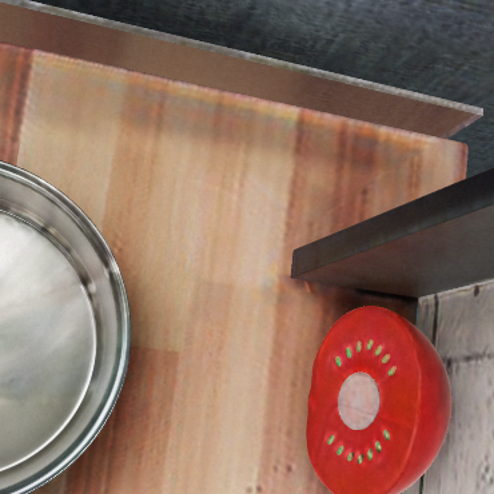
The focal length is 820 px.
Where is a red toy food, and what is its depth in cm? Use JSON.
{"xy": [367, 381], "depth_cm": 24.6}
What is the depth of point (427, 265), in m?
0.23
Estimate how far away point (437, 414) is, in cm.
23.3
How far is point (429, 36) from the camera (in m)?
0.35
